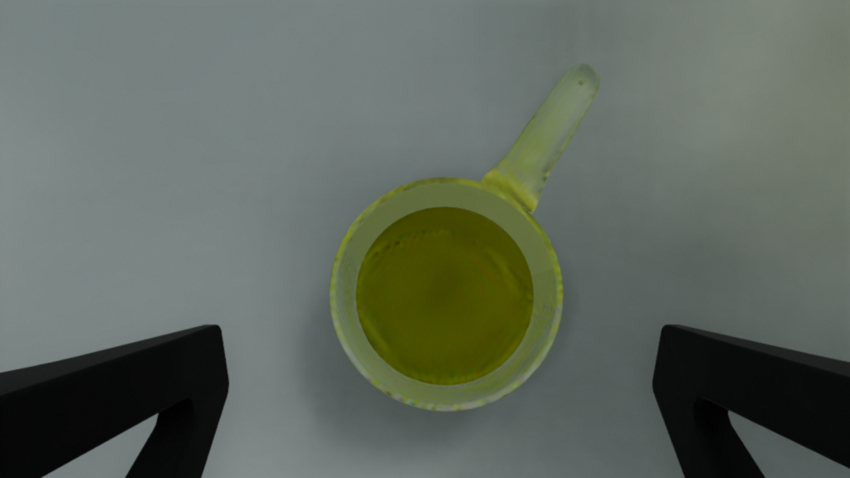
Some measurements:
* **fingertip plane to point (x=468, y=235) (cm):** 5
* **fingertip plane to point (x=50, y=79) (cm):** 9
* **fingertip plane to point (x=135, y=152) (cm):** 8
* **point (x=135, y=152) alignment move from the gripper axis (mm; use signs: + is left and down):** [94, -23]
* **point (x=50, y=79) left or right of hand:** left
